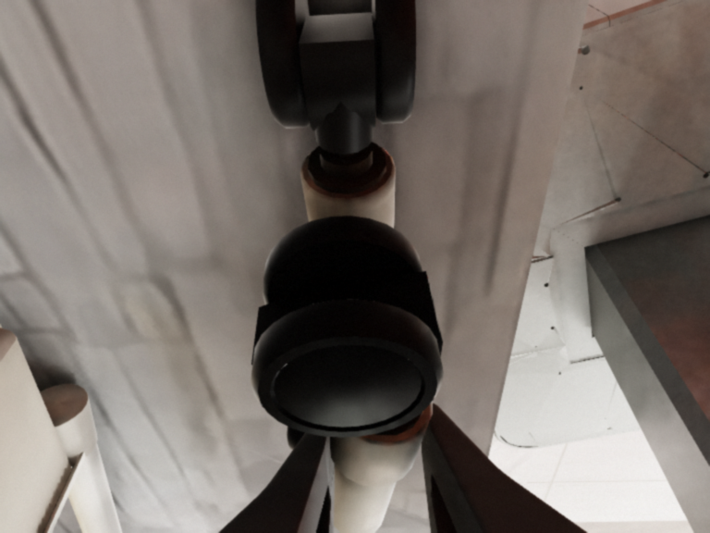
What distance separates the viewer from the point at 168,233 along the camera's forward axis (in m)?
0.141

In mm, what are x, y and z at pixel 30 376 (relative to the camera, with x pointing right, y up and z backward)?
(-99, -33, -151)

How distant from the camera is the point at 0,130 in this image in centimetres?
12.1

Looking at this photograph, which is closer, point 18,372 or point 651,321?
point 18,372

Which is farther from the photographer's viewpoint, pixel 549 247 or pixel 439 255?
pixel 549 247

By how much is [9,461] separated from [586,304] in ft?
1.541

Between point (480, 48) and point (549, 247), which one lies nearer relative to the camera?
point (480, 48)

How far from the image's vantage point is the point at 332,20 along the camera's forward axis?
0.089m

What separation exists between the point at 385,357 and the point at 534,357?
503 mm

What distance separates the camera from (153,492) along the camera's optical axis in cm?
24.0

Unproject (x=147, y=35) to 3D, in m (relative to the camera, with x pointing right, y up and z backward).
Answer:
(-0.045, 0.050, -0.107)

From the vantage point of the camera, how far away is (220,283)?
15.3 centimetres

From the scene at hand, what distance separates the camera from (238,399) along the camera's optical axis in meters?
0.192

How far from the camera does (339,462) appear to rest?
103 mm

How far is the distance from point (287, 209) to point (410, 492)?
17.0cm

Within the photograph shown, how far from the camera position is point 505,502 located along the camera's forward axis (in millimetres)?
66
